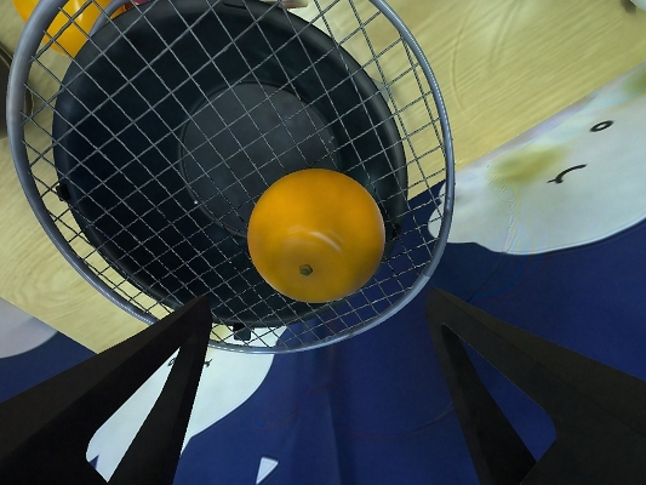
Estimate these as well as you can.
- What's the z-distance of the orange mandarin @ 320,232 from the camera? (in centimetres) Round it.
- ~12 cm.
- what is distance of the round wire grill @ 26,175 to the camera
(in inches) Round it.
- ~6 in.
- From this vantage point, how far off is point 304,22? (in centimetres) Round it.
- ~14 cm.
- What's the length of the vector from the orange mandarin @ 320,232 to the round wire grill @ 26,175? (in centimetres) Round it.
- ~18 cm.
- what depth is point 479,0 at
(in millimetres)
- ~269 mm.
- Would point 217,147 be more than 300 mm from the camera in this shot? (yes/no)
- No.
